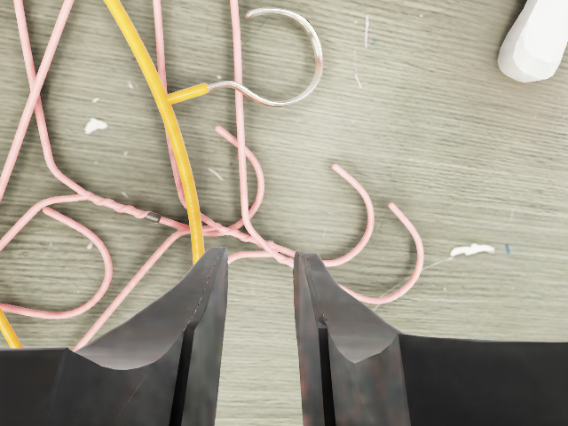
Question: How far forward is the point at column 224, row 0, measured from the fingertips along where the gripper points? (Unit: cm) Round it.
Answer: 14

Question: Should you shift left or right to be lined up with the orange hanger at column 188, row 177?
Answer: left

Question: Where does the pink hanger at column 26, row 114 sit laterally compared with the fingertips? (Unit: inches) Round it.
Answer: left 4

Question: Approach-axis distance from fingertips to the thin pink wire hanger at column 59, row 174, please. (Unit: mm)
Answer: 69

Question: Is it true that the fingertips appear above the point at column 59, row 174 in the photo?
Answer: no

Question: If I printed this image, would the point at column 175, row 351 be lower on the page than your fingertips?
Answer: yes

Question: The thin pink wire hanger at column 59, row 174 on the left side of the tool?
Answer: yes

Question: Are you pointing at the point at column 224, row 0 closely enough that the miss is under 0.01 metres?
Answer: no

